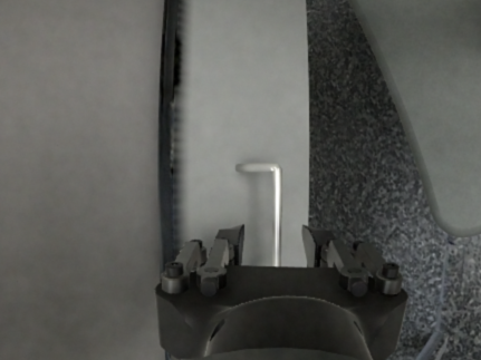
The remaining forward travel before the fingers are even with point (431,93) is 33 centimeters.
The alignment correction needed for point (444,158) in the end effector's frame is 29 centimeters right and 2 centimeters up.
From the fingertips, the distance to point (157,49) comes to 14 centimeters.
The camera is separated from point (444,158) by 52 centimeters.
